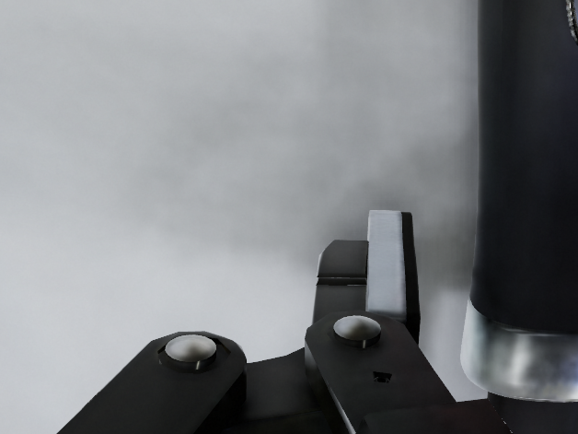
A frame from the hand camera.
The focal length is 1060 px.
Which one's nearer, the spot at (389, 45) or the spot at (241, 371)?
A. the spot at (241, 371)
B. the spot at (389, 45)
A.
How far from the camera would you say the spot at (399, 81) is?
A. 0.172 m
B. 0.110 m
A.
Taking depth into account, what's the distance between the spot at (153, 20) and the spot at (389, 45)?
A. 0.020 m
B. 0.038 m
B.
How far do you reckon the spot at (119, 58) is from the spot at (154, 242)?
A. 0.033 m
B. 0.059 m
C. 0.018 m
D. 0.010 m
A.
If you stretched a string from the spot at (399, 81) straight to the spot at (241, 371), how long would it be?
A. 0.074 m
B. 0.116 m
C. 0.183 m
A.
